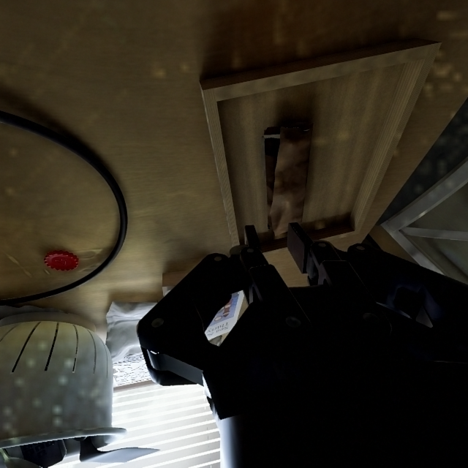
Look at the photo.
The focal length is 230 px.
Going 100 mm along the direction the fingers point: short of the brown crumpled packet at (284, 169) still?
no

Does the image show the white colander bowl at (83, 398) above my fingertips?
no

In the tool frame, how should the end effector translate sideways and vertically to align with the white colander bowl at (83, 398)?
left 208 mm, down 220 mm

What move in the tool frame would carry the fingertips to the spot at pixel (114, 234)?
left 158 mm, down 33 mm, forward 82 mm

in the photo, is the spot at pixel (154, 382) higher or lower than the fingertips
lower

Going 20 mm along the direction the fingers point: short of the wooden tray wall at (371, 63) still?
yes

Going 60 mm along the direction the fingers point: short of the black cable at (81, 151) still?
no

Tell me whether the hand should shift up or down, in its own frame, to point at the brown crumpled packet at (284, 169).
up

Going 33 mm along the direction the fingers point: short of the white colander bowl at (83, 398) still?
no

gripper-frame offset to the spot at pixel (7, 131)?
left 192 mm, up 72 mm, forward 35 mm

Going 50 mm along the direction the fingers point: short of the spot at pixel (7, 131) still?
no

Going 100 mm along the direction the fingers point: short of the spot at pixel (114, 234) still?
no

